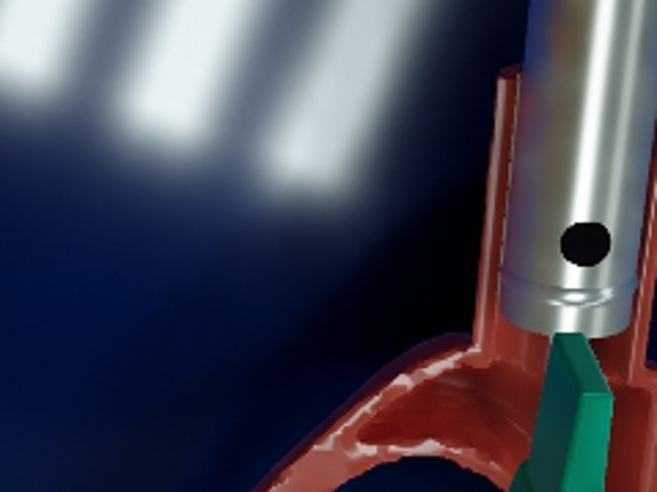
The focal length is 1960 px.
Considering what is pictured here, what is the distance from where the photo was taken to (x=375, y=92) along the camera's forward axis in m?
0.135

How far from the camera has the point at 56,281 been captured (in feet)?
0.455

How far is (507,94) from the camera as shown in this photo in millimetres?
127

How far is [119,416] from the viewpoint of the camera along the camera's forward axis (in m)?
0.143

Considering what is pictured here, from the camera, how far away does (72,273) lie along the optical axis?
5.46 inches

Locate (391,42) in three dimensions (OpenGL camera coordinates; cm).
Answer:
(0.4, 1.4, -13.4)

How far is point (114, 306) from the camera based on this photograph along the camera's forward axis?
0.140m

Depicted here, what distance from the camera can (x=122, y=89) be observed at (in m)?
0.134

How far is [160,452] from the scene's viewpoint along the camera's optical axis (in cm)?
14.4

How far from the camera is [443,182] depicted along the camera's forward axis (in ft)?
0.453
